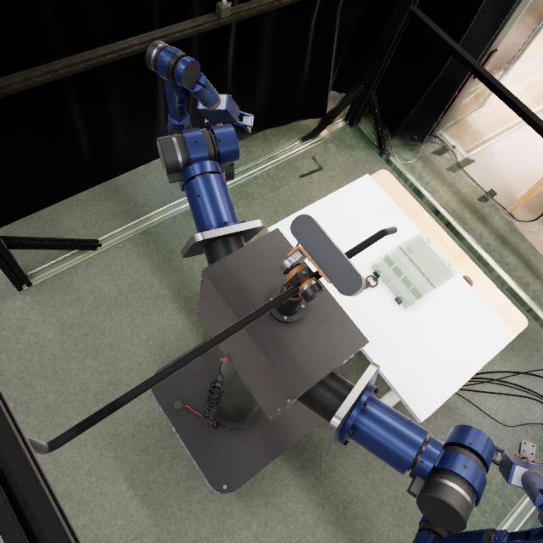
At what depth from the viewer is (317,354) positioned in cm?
83.7

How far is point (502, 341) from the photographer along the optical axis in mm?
1598

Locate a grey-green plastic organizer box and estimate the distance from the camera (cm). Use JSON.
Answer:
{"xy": [400, 275], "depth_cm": 161.8}

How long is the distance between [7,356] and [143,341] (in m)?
0.56

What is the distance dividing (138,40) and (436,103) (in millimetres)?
1751

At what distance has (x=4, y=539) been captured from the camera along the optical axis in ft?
1.17

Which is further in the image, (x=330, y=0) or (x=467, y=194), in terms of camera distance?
(x=467, y=194)

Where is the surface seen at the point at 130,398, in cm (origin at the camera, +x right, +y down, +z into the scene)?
(-18.7, 16.8, 61.7)

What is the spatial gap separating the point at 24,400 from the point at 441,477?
5.623 ft

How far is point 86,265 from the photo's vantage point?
2.19 m

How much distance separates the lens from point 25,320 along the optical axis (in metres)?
2.04

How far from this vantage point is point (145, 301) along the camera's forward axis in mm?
2164

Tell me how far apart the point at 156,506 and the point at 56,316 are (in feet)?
2.99

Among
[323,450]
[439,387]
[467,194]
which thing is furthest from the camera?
[467,194]

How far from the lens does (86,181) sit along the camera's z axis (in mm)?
2287

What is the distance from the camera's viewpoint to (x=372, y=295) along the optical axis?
5.209 ft

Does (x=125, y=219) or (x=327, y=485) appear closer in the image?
(x=327, y=485)

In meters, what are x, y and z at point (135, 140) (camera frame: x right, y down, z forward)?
(-0.656, -0.632, 2.245)
